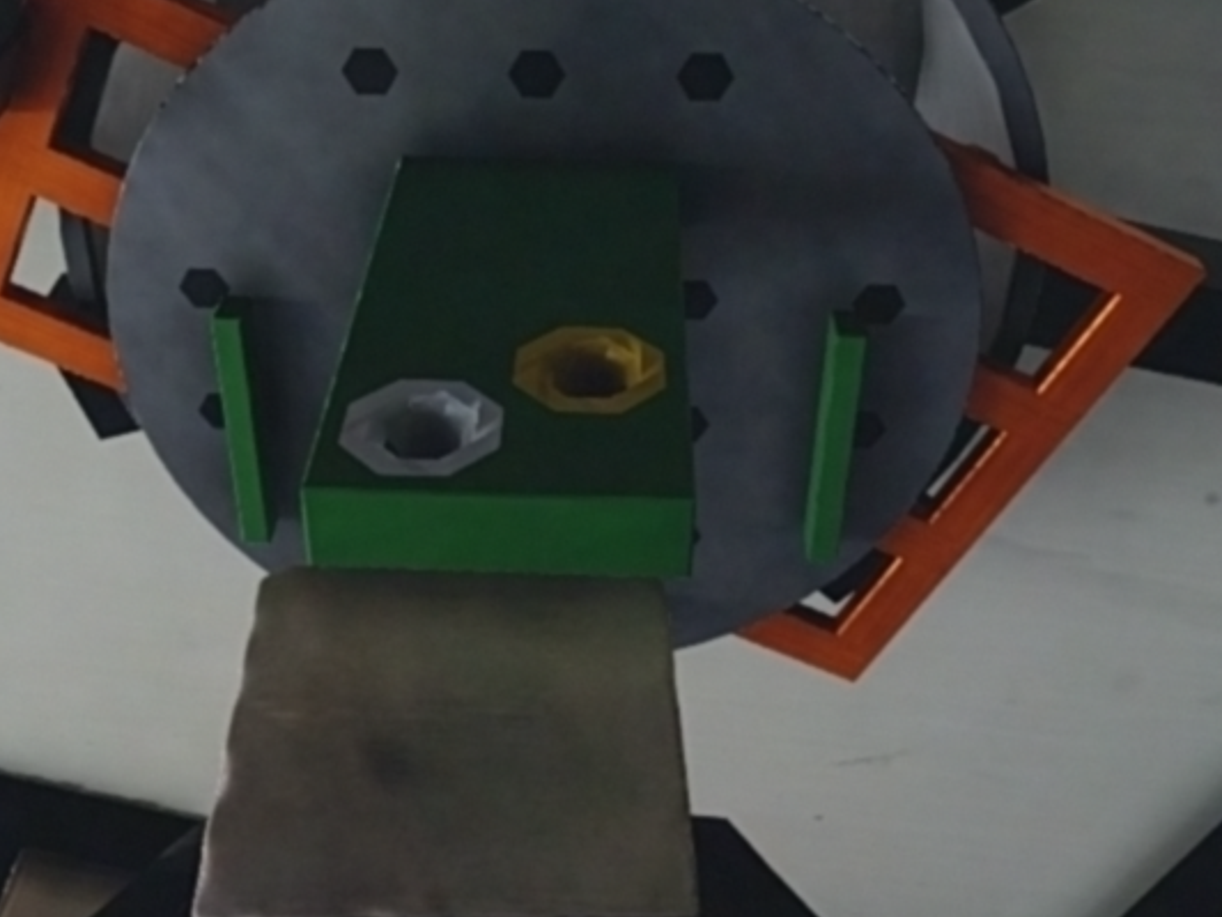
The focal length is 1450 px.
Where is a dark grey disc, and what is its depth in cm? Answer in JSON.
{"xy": [563, 196], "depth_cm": 17.0}
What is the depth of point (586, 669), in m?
0.131
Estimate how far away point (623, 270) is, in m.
0.156
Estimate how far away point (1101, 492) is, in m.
0.305
